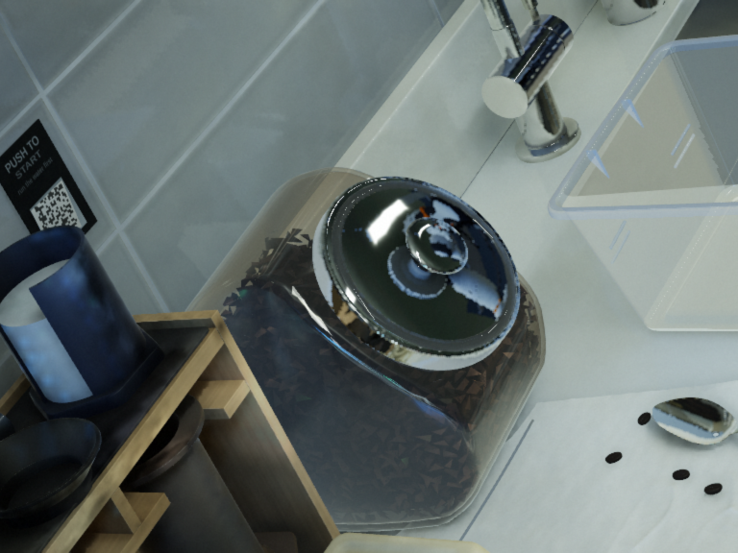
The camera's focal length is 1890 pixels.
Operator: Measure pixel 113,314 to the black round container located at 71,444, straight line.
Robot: 7.7 centimetres.
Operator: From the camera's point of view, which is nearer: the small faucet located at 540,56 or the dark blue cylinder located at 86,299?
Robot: The dark blue cylinder.
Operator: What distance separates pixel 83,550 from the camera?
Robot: 100.6 centimetres.
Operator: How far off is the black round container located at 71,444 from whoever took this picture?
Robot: 100.0 centimetres.
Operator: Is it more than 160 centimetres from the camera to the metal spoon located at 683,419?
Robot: Nope.
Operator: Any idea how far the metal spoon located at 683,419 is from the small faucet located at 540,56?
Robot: 41.4 centimetres.
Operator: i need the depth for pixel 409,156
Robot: 142.8 centimetres.
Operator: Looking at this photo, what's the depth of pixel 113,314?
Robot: 103.1 centimetres.
